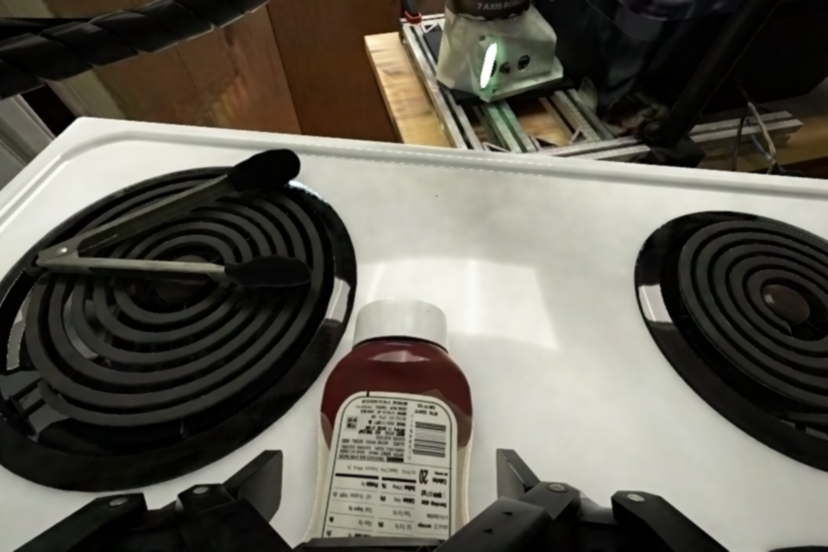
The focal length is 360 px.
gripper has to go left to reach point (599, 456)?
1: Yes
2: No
2
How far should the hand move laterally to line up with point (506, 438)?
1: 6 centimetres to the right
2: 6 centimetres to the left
1
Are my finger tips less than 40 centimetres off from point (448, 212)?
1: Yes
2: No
1
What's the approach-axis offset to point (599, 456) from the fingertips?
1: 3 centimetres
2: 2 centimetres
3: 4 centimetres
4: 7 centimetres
3
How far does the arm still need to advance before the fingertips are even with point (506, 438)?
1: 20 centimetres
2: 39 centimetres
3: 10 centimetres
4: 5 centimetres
4
